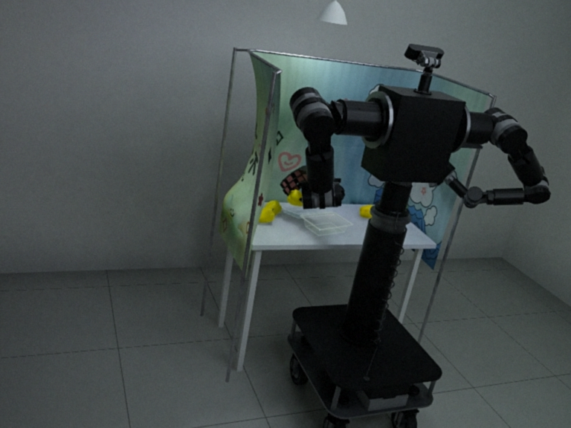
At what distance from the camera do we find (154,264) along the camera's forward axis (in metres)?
3.617

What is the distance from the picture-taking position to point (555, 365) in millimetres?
3357

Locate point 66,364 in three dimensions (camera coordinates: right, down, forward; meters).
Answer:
(-1.049, 0.721, 2.673)

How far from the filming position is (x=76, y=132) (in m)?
3.101

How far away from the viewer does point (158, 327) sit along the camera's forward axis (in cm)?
305.9

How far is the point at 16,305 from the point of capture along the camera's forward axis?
119.44 inches

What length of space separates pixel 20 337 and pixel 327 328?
153.8 centimetres

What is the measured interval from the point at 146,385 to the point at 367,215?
1408mm

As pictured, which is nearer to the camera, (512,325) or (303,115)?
(303,115)

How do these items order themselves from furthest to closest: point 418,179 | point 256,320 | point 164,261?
point 164,261
point 256,320
point 418,179

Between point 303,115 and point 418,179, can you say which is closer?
point 303,115

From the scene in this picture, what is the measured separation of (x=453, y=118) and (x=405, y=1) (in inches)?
63.00

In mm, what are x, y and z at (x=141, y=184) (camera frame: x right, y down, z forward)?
(-866, -177, 3359)

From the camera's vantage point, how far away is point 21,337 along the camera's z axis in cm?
279.6

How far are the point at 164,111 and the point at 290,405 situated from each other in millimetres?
1760

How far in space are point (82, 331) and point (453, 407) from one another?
195.9 centimetres

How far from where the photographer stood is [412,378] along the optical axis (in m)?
2.367

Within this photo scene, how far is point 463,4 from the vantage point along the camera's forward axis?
360.2cm

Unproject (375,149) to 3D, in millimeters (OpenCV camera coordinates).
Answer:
(357, -254, 2206)

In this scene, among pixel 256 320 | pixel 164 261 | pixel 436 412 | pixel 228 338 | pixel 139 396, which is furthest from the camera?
pixel 164 261

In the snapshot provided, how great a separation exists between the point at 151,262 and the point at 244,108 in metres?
1.162

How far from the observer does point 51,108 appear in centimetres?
300.3

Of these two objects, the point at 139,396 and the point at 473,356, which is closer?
the point at 139,396
